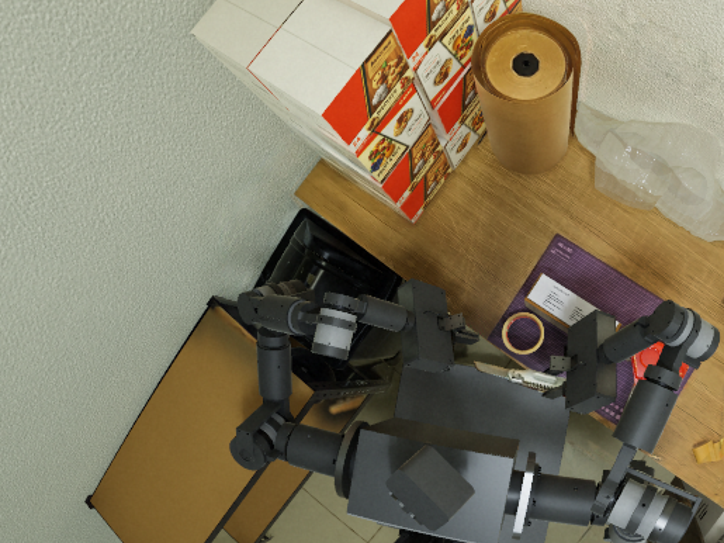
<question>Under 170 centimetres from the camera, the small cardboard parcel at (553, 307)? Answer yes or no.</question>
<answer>yes</answer>
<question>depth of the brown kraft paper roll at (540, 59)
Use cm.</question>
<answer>91.5 centimetres</answer>
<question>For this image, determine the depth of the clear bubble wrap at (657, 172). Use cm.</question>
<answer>111.2 centimetres</answer>
